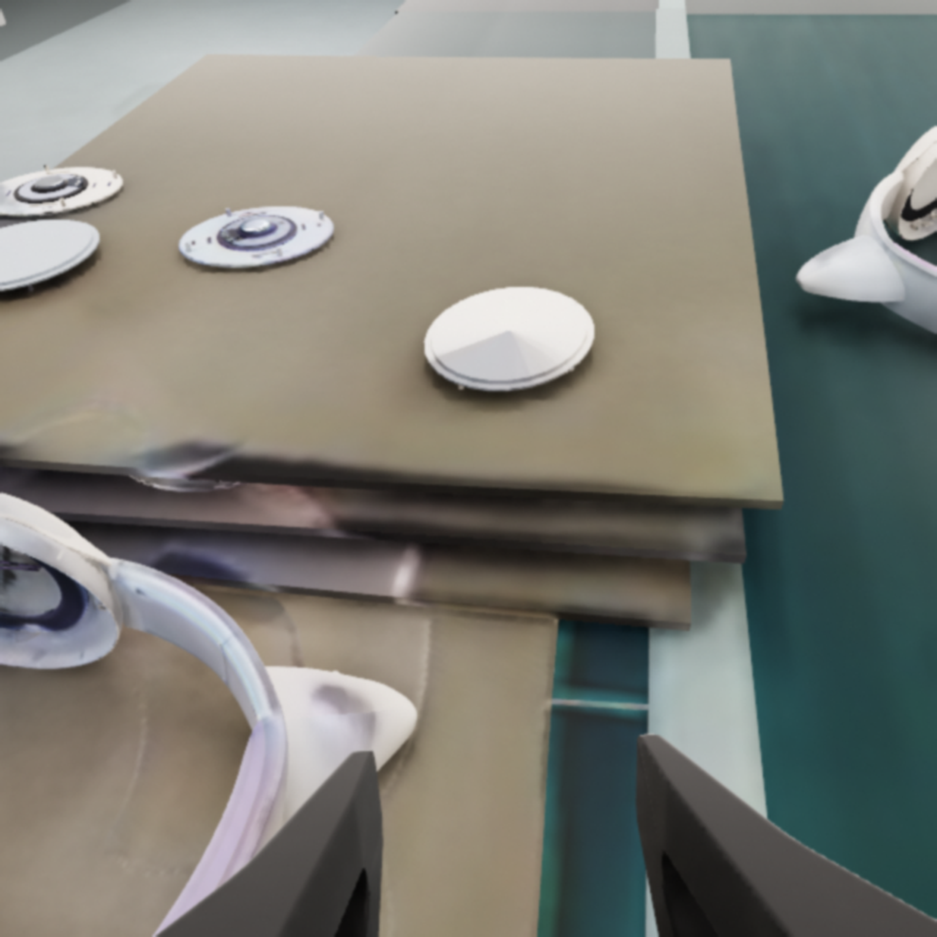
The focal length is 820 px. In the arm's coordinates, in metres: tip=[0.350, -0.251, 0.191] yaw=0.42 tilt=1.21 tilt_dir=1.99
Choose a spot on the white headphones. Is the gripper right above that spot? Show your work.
White headphones: pixel (887, 264)
Going straight down, the gripper lands: below the image
Offset right in the image ≈ 0.232 m
Offset up in the image ≈ 0.350 m
Image right, in the arm's axes = (cos(yaw), sin(yaw)) = (cos(0.42), sin(0.42)) = (0.913, 0.408)
Image up, in the arm's axes = (-sin(yaw), cos(yaw)) = (-0.408, 0.913)
Move = offset right * image right + offset up * image up = 0.232 * (0.913, 0.408) + 0.350 * (-0.408, 0.913) = (0.069, 0.414) m
New position = tip + move = (0.350, -0.251) + (0.069, 0.414) = (0.419, 0.163) m
Distance to move = sqrt(0.069^2 + 0.414^2) = 0.420 m
Lined up (within 0.02 m)? 0.420 >= 0.02, so no
